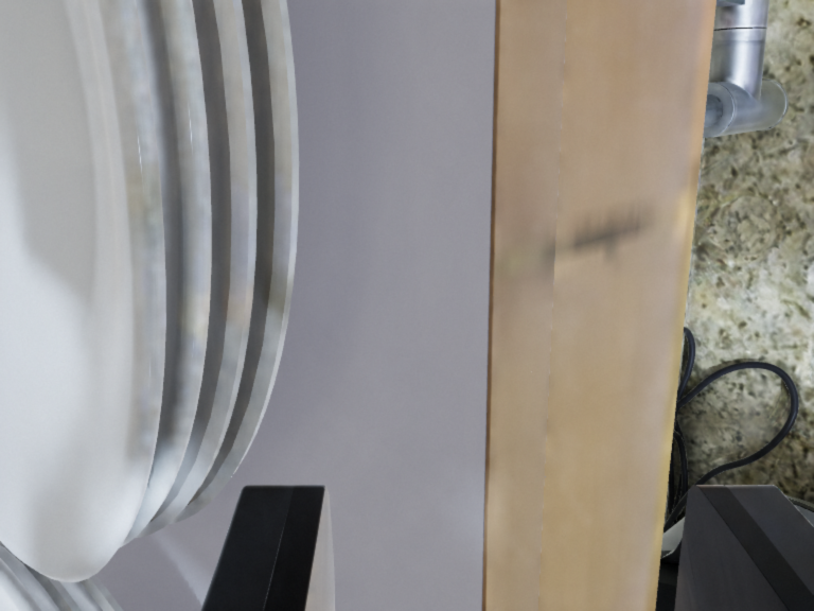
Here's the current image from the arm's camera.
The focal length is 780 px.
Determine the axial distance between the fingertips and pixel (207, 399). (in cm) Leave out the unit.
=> 5.9
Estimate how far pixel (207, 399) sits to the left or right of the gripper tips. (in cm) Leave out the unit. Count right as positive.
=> -4.4
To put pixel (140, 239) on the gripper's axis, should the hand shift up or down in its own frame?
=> up
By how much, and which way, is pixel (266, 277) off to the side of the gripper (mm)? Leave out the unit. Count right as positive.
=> -33
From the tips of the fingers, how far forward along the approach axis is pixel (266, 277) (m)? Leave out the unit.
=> 0.057
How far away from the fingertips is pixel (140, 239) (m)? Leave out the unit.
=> 0.064
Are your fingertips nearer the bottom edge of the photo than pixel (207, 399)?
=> yes
